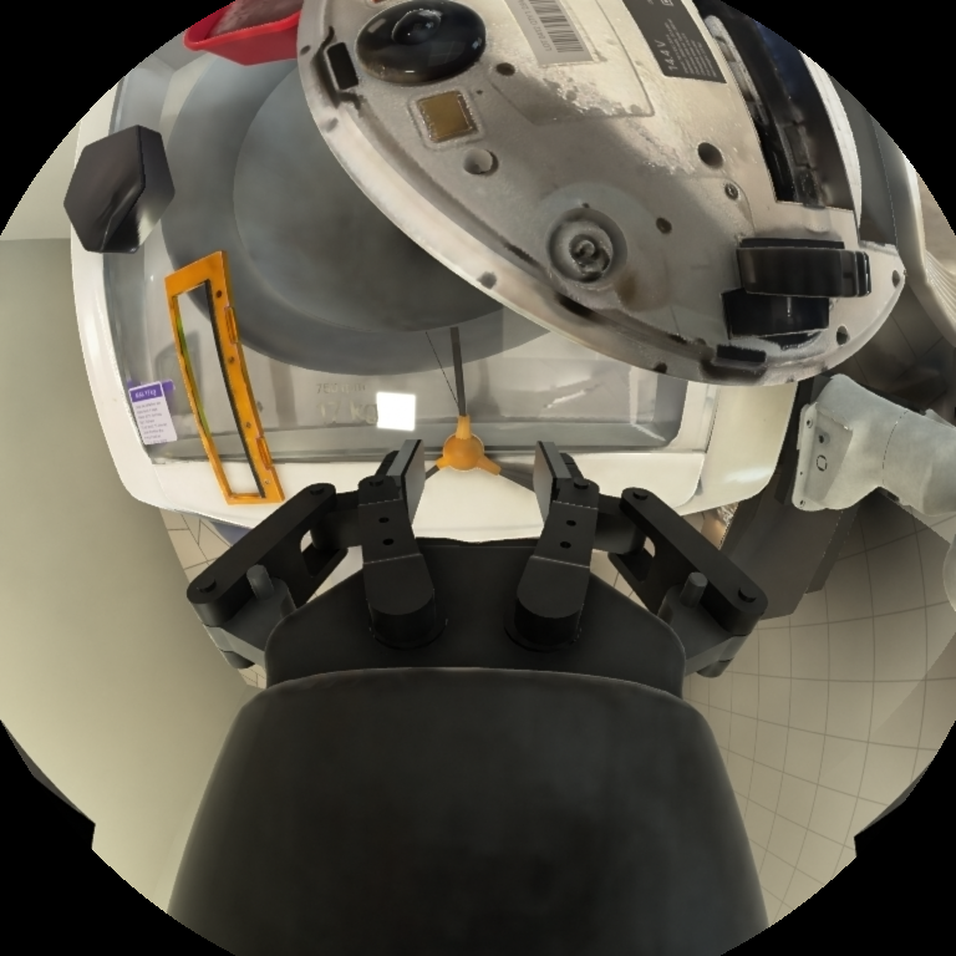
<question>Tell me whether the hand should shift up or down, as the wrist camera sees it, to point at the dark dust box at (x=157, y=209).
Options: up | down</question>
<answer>up</answer>
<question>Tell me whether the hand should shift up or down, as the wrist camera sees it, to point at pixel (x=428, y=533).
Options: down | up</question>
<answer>down</answer>
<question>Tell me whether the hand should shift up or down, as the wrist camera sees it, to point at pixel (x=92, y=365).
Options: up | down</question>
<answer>up</answer>
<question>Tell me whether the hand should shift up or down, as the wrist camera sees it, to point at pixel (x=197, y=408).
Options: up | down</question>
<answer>up</answer>
